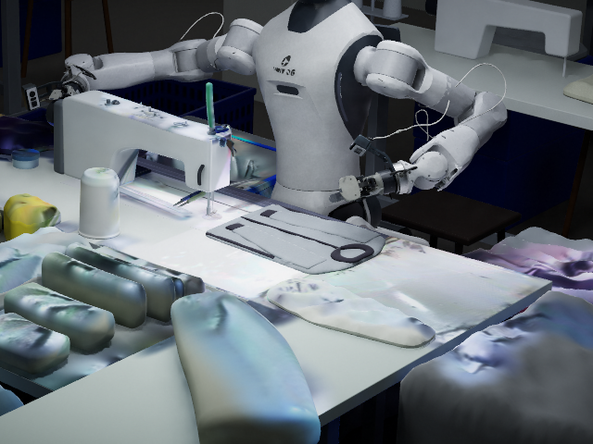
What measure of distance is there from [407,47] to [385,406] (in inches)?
37.70

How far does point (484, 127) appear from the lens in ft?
13.425

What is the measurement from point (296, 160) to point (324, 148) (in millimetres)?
82

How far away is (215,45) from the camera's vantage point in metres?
4.389

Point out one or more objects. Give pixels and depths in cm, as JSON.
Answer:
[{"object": "white cylindrical container", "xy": [92, 192], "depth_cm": 385.6}, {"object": "dark furniture", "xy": [433, 205], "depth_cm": 499.8}]

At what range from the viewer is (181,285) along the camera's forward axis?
358.9 centimetres

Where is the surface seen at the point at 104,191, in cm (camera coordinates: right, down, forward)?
(-45.4, -7.1, 385.5)

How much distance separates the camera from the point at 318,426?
9.631 feet

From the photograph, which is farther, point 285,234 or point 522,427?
point 285,234

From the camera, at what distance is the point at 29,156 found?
4.327 metres

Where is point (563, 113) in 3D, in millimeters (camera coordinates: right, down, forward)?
(820, -334, 5007)

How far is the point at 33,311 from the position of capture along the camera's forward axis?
11.439 feet

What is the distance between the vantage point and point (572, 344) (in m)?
3.418

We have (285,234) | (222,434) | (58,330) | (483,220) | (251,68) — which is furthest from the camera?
(483,220)

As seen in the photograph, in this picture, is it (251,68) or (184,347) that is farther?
(251,68)

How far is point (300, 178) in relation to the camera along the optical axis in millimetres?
4185

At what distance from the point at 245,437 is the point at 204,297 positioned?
0.578 meters

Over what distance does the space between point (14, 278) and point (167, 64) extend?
1.090 m
